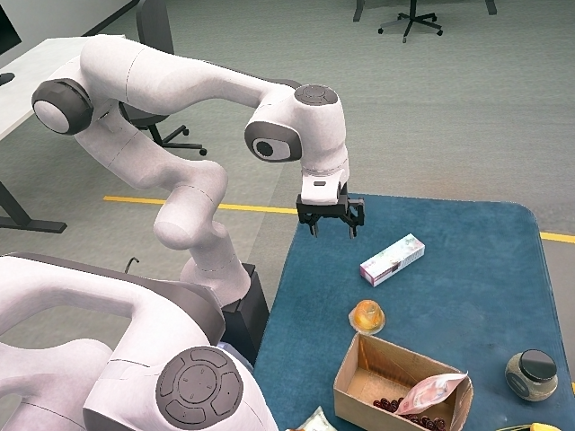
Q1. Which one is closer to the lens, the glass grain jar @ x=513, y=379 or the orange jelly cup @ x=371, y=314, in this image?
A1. the glass grain jar

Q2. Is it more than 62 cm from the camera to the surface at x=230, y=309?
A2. yes

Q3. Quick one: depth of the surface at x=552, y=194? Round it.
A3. around 230 cm

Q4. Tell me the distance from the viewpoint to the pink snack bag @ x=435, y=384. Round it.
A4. around 77 cm

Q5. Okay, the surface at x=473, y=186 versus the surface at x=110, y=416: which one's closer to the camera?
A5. the surface at x=110, y=416

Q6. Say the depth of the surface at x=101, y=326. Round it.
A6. around 206 cm

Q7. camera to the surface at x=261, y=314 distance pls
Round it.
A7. around 131 cm

